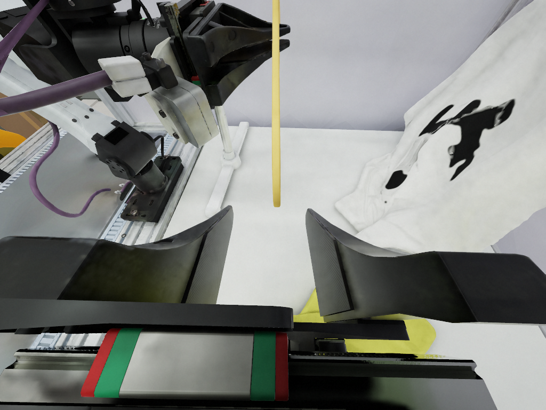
What is the depth value of the yellow hanger near [276, 113]? -> 127 millimeters
please estimate depth for the clothes rack near [215, 203] -> 425 millimeters
In three-dimensional space, how far apart are the spot at pixel [26, 141] and the spot at pixel [112, 31]? -> 810 millimeters
please estimate depth for the spot at pixel [26, 141] -> 603 millimeters
In this picture, how far from the camera is the spot at pixel [112, 31]? -> 167 millimeters
Give an estimate of the distance between the clothes rack near [215, 203] and the yellow hanger near [276, 113]. -> 334 millimeters
Nearer to camera: the spot at pixel [445, 83], or the spot at pixel [159, 256]? -> The spot at pixel [159, 256]
